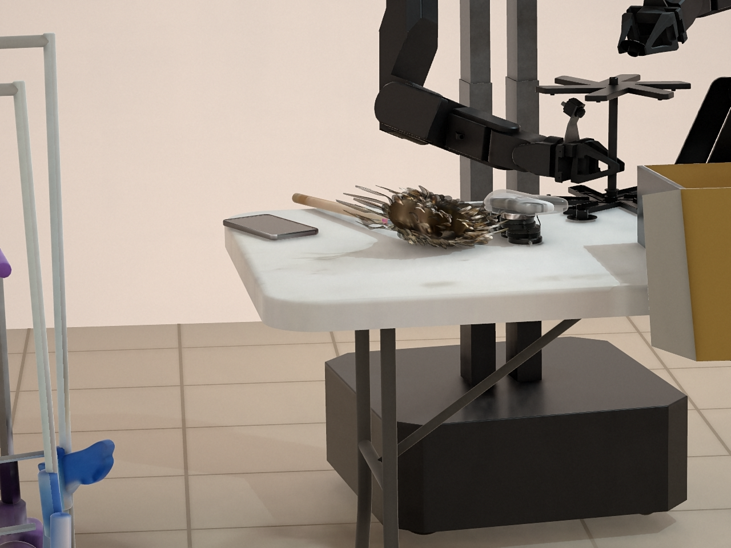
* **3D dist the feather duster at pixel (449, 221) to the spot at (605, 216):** 0.4 m.
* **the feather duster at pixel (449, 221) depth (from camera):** 4.4 m.
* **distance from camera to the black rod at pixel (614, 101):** 4.8 m.
